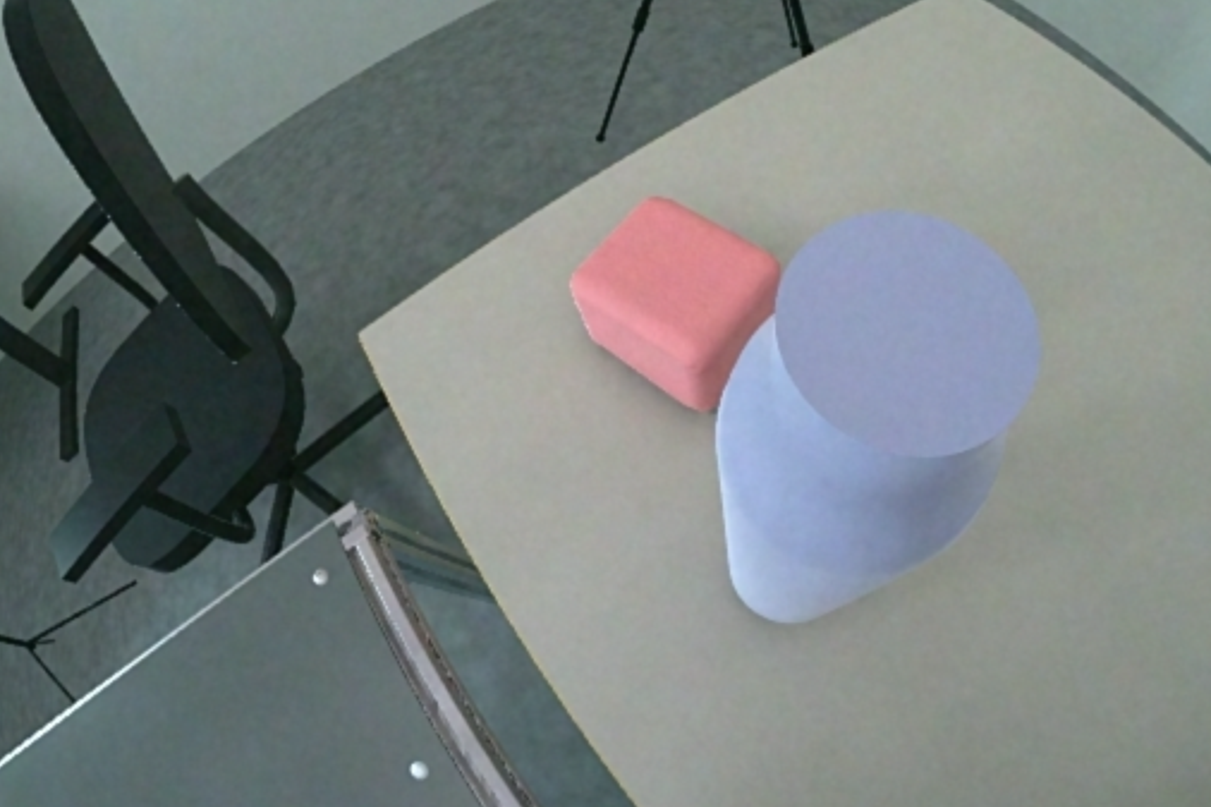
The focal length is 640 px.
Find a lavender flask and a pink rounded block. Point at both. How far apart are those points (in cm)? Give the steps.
Lavender flask: pixel (838, 501), depth ≈ 11.8 cm
Pink rounded block: pixel (695, 334), depth ≈ 33.1 cm
Offset across the image ≈ 3.8 cm
Depth offset = 33.1 - 11.8 = 21.3 cm
Total distance = √(offset across the image² + depth offset²) = √(3.8² + 21.3²) = 21.6 cm
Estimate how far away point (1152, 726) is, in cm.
25.2
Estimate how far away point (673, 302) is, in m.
0.342
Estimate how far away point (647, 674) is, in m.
0.325
